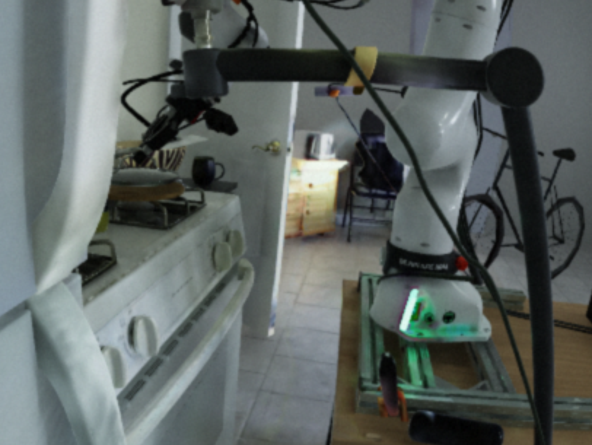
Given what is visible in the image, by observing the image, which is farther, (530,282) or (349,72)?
(530,282)

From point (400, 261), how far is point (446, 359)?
0.656 feet

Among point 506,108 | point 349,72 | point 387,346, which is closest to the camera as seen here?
point 349,72

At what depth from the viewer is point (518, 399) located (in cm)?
70.7

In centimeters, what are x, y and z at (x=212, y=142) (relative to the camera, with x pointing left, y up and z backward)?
(39.9, 38.9, -249.4)

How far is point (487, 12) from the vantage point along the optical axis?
0.735m

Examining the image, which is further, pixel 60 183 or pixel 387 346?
pixel 387 346

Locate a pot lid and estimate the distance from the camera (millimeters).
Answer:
[139, 180], 936 millimeters

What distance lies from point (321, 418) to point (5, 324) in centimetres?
174.5

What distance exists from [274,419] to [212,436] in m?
0.810

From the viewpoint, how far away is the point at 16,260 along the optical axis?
27.3 centimetres

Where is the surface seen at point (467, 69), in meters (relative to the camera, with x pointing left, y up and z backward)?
(-0.134, 0.119, -0.385)

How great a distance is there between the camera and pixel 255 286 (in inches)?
96.31

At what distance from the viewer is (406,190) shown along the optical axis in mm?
887

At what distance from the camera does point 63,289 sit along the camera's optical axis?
335 millimetres

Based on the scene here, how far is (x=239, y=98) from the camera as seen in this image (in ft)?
7.697

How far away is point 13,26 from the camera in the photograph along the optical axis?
242 mm

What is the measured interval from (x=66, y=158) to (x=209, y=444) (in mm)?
938
